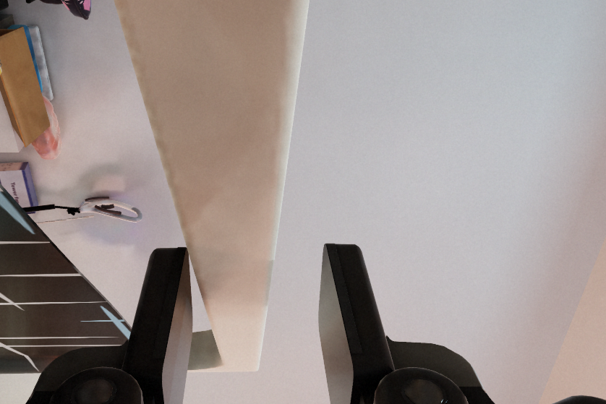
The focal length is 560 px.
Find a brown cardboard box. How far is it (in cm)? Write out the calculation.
Location: (18, 79)
Endpoints: (3, 28), (33, 140)
Apparent span = √((33 - 3)² + (140 - 28)²) = 116 px
Actual span ≈ 29.0 cm
Depth = focal length · actual span / apparent span = 560 · 29.0 / 116 = 140.0 cm
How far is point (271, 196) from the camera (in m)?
0.066
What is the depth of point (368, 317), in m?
0.089
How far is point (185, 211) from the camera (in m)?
0.070
